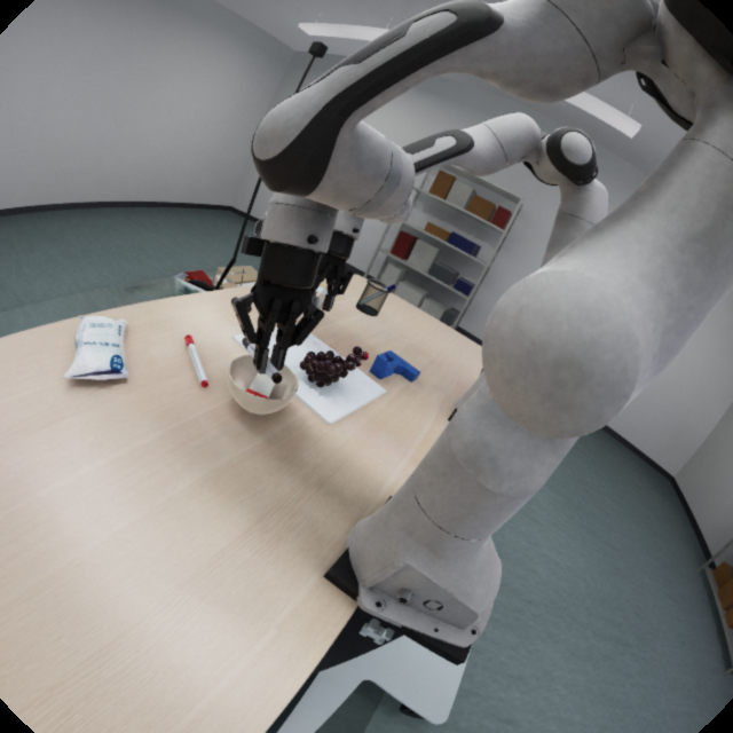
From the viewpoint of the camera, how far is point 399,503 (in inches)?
13.07

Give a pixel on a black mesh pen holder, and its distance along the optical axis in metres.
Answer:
[371,296], 1.097 metres

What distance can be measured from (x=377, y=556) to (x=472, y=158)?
0.661 m

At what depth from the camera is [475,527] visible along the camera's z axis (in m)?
0.273

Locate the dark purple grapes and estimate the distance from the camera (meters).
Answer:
[332,365], 0.617 meters

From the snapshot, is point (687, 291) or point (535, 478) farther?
point (535, 478)

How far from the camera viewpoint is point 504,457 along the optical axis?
25.7cm

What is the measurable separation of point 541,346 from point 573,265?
56 millimetres

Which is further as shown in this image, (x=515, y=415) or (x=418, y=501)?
(x=418, y=501)

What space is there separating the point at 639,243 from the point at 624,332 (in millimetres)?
74

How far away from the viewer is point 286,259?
0.379 metres

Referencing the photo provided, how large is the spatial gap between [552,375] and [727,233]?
0.170m

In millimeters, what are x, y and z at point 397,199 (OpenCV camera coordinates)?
(33, -174, 325)

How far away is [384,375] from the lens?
0.786 metres

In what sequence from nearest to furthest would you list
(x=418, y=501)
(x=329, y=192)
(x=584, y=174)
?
1. (x=329, y=192)
2. (x=418, y=501)
3. (x=584, y=174)

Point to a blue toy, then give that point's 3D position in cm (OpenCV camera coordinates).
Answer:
(384, 370), at (4.1, 0.9, 78.1)

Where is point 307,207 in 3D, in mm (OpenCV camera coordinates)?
(-67, -181, 356)

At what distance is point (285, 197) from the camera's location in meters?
0.354

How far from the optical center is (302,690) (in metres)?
0.519

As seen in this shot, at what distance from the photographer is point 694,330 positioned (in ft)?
0.503
